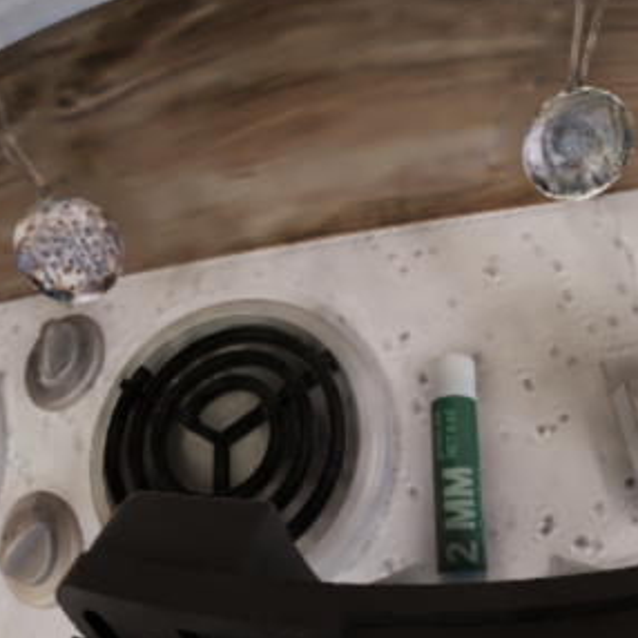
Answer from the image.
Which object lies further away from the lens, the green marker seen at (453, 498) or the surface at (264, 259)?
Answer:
surface at (264, 259)
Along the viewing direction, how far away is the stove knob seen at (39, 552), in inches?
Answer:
7.8
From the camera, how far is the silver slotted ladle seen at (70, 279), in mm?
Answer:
208
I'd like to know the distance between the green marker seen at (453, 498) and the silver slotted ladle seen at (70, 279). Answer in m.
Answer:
0.170
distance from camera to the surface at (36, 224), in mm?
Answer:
189
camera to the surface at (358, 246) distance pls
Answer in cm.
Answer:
24.9
